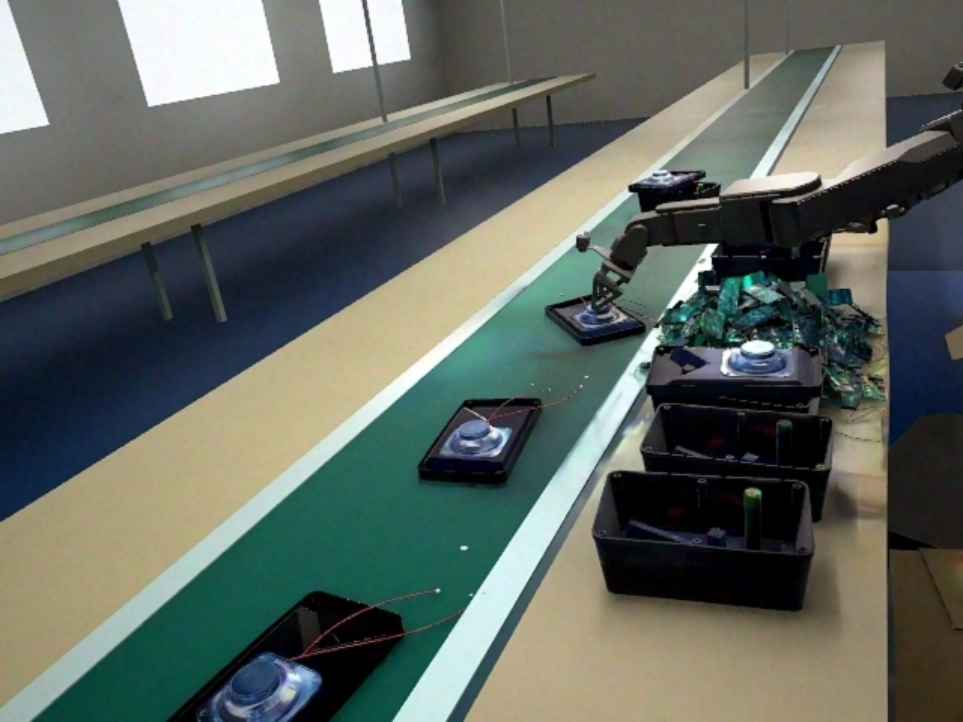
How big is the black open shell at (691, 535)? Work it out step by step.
Physical size: about 23.9 cm
Opposite edges: (593, 526), (815, 548)
Size in the image = sqrt((815 - 593)^2 + (548 - 526)^2) = 223 px
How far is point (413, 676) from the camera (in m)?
0.83
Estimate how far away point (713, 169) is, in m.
3.06
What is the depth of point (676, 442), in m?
1.14
